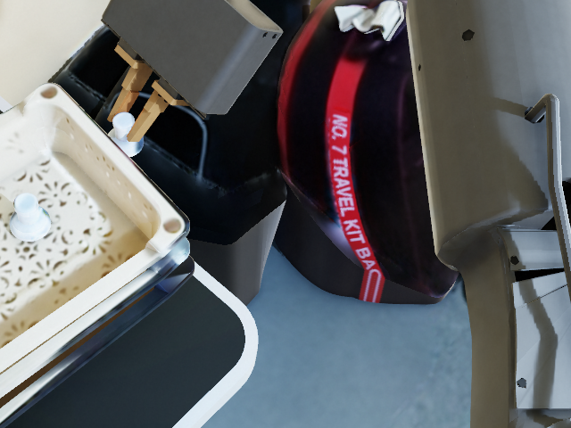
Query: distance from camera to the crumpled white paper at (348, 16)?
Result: 4.9 ft
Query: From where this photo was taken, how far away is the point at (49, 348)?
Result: 2.5 ft
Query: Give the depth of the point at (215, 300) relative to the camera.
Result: 3.0 ft
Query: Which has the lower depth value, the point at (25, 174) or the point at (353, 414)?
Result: the point at (25, 174)
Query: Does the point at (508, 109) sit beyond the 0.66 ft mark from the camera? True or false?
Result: true
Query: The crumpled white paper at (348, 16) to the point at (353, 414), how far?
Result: 2.1 ft
